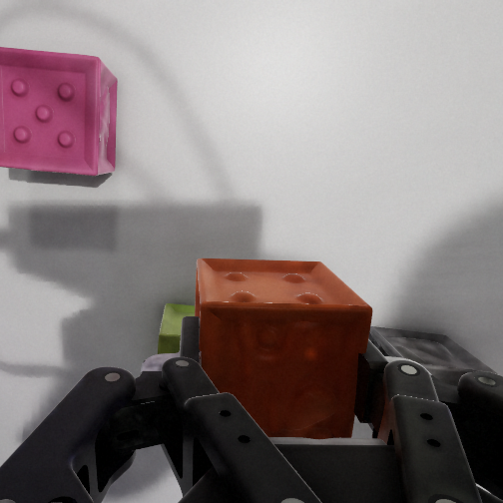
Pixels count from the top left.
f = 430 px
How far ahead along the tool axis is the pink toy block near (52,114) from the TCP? 7.0 centimeters.
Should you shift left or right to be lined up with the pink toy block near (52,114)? Easy: left.
